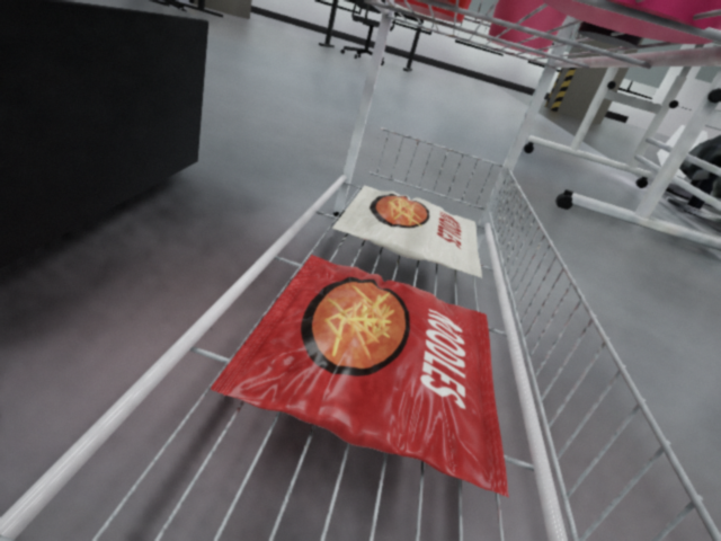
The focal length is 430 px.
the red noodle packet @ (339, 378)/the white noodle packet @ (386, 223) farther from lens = The white noodle packet.
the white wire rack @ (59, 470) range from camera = 7.9 in.
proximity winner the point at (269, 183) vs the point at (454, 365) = The point at (454, 365).
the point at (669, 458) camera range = 6.9 in.
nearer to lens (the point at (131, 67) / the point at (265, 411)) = The point at (265, 411).
